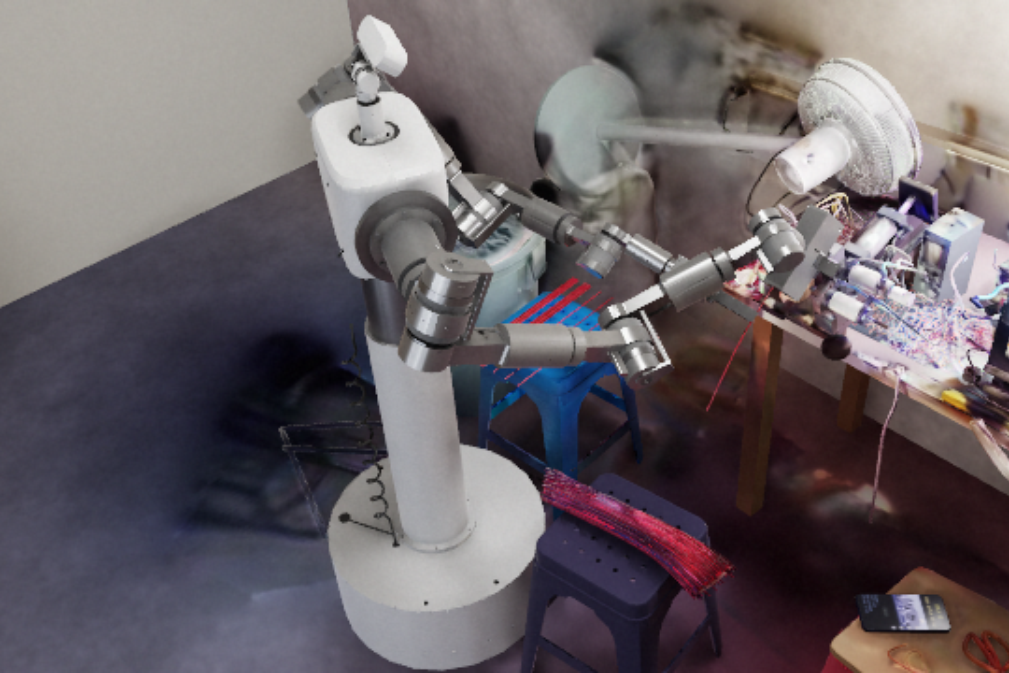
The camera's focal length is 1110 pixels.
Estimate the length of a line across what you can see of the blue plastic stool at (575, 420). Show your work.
Physical span: about 42.7 cm
Endpoints: (478, 424), (638, 418)
Apparent span = sqrt((638 - 478)^2 + (424 - 418)^2) = 160 px
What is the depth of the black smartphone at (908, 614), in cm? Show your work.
Physical span: about 16.1 cm
Endpoints: (858, 614), (947, 614)
Apparent span = 947 - 858 = 89 px
Depth = focal length * physical span / apparent span = 1110 * 16.1 / 89 = 200.8 cm
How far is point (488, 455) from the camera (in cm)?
274.5
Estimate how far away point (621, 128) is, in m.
3.075
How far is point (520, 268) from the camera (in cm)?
295.3
